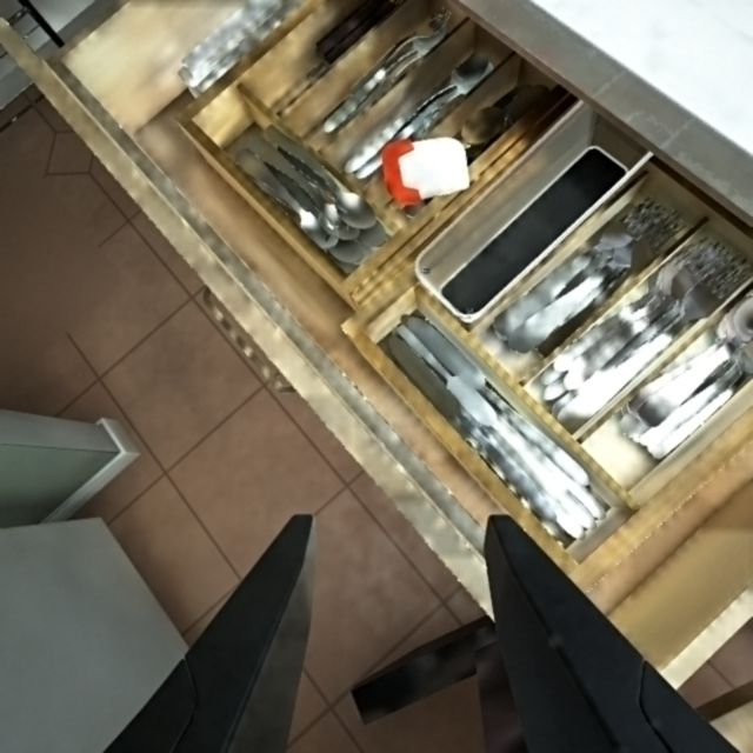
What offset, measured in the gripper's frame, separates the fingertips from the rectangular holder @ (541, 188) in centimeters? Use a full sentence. For the jaws to reach the rectangular holder @ (541, 188), they need to travel 15.2 centimeters right, 1.4 centimeters up and 40.9 centimeters forward.
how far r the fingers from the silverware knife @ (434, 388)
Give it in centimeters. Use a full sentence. The silverware knife @ (434, 388) lies roughly 34.7 centimeters from the fingertips.
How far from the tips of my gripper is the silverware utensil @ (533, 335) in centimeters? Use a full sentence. From the fingertips, the distance to the silverware utensil @ (533, 335) comes to 37.9 centimeters.
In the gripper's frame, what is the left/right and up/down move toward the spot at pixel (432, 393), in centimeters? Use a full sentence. The sideways and vertical offset from the gripper's axis to the spot at pixel (432, 393) is 4.7 centimeters right and 15.2 centimeters down.
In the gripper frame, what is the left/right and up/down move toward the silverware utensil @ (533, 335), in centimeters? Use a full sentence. The sideways and vertical offset from the gripper's axis to the silverware utensil @ (533, 335) is 14.2 centimeters right and 10.5 centimeters down.
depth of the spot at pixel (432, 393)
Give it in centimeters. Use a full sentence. The distance from the camera to the spot at pixel (432, 393) comes out to 44.1 centimeters.
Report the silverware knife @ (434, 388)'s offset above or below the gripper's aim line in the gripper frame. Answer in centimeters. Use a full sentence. In the gripper's own frame, the vertical correction needed to align with the silverware knife @ (434, 388) is 14.8 centimeters down.
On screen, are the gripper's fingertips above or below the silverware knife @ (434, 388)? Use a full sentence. The gripper's fingertips appear below the silverware knife @ (434, 388) in the camera image.
